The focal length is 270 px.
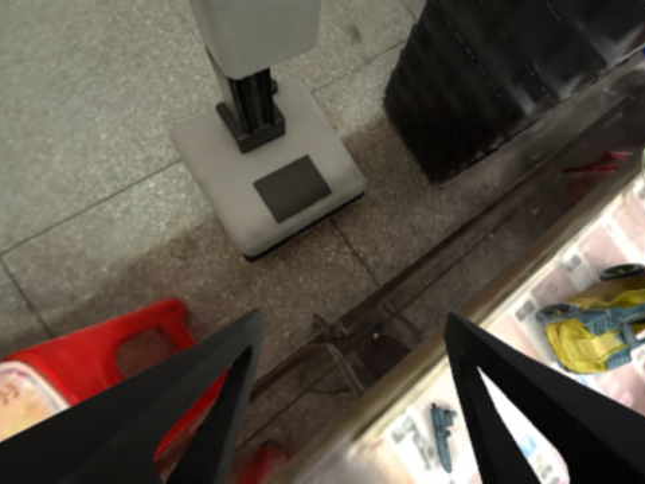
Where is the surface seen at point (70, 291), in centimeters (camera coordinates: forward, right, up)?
(93.4, -79.3, -15.7)

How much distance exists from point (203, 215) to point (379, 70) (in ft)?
3.21

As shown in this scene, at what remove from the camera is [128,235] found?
97.9 centimetres

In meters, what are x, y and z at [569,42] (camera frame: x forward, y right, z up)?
(0.499, 0.499, 0.401)

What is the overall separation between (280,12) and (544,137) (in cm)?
144.4

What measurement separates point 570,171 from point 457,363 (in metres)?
1.64

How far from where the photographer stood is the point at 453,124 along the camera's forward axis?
2.791 ft

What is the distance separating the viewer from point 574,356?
0.25 m

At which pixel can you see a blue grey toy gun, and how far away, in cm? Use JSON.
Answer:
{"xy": [442, 449], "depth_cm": 25.3}

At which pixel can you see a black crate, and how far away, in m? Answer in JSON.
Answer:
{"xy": [450, 62], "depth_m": 0.747}

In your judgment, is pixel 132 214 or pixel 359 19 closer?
pixel 132 214

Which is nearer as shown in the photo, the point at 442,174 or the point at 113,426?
the point at 113,426

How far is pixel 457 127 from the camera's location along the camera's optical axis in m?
0.84

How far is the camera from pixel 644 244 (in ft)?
1.08

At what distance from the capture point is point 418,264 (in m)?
0.94

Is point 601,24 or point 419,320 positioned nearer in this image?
point 601,24

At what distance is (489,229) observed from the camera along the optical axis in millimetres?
1110

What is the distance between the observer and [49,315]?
91.7 centimetres

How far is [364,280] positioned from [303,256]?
10.00 inches
